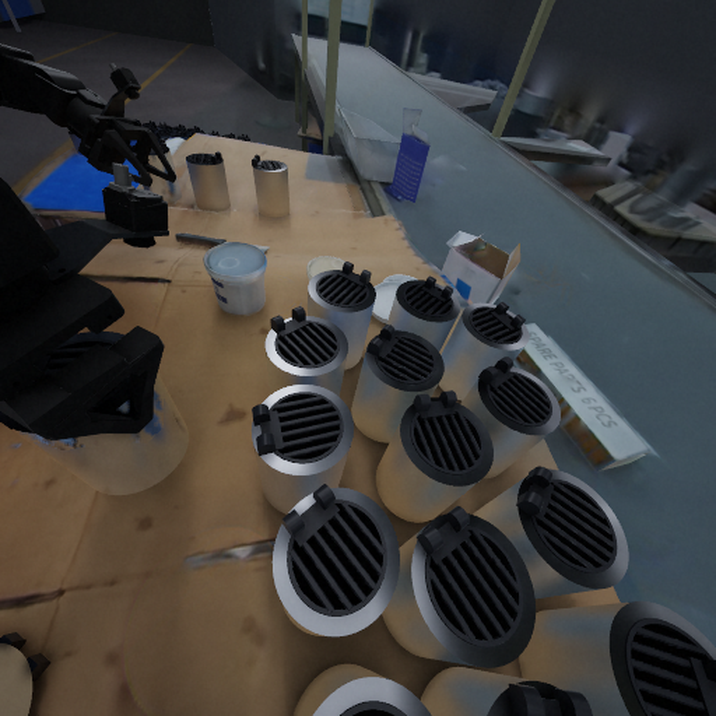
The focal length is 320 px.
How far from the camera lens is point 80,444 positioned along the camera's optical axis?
198 millimetres

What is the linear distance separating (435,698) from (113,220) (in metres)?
0.389

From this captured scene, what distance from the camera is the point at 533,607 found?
0.205 m

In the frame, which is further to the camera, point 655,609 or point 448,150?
point 448,150

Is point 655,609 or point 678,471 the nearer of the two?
point 655,609

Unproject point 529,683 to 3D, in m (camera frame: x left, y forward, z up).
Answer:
(-0.097, 0.180, -0.185)

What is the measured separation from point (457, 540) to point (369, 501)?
6.6cm

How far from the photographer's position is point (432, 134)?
1630mm

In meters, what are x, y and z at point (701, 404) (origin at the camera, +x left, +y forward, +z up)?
(-0.654, 0.604, -0.089)

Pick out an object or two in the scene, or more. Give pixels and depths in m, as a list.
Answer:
- silver cylinder [351,540]: 0.214 m

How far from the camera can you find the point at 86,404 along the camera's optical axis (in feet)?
0.500

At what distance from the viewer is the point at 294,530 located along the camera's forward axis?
0.201m

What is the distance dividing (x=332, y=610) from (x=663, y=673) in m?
0.202

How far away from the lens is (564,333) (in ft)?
2.270

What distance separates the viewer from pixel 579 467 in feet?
1.576

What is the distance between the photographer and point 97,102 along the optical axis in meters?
0.503

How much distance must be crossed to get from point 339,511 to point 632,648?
198 millimetres

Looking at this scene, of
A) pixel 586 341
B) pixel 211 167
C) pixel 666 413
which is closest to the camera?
pixel 666 413
